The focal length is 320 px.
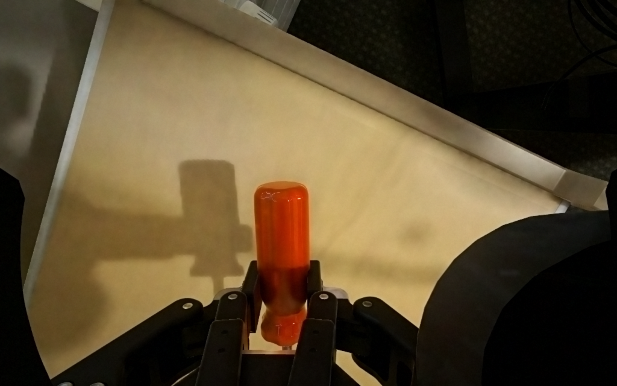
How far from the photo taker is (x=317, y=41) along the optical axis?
857 mm

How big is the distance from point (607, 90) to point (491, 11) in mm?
573

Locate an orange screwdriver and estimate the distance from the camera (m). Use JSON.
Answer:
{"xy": [281, 315], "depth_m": 0.171}

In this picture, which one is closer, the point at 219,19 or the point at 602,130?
the point at 219,19

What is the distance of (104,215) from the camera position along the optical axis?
23.0 cm

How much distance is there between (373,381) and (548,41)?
1026 mm

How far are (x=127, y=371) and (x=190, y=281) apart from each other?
0.139 meters

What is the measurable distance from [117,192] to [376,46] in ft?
2.671

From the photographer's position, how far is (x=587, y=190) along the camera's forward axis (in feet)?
0.733

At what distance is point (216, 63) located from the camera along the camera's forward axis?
0.209 m

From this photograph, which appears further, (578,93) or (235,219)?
(578,93)

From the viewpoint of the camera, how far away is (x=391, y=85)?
21.4 centimetres

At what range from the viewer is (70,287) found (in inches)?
9.51

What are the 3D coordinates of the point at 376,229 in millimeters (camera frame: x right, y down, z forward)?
(50, 27, 239)

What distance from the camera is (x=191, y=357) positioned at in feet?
0.445

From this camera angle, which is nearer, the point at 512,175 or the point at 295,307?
the point at 295,307

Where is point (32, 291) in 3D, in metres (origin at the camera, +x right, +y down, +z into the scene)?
(-0.206, 0.074, 0.241)

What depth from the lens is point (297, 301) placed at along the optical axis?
0.168 metres
